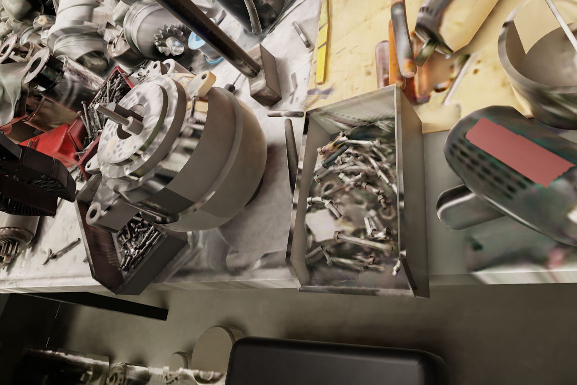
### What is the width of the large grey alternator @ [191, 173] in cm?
Roughly 16.1 centimetres.

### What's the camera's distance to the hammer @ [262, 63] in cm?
About 58.2 centimetres.

